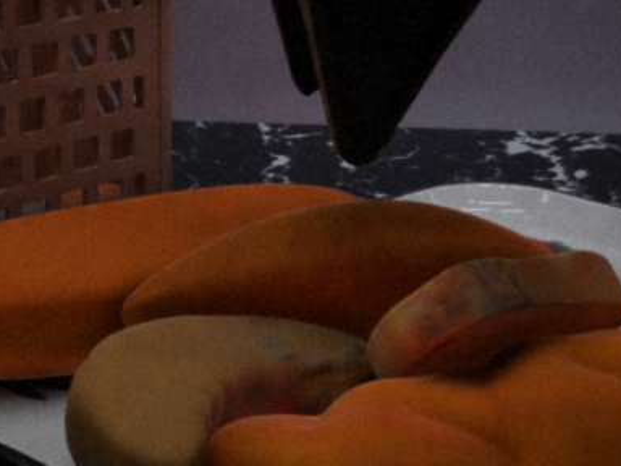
distance from camera to point x=337, y=382?
Answer:
Looking through the camera, point x=337, y=382 is about 599 mm away.
So how far away from us is point x=545, y=449 in this picture?
Answer:
From the viewpoint of this photo, point x=545, y=449 is 548 mm away.
Identify the one closer to the camera: point x=62, y=413 or point x=152, y=73.
Answer:
Comparing how far point x=62, y=413 and point x=152, y=73 are from the camera, the nearer is point x=62, y=413.
hey which is further back, point x=266, y=440 or point x=12, y=423
Answer:
For point x=266, y=440 versus point x=12, y=423, the deeper object is point x=12, y=423.
depth of point x=576, y=180
Answer:
Measured from the camera, point x=576, y=180 is 927 mm away.
From point x=12, y=423, how far is point x=266, y=440?
Answer:
The distance from point x=12, y=423 to point x=266, y=440 is 128 mm.
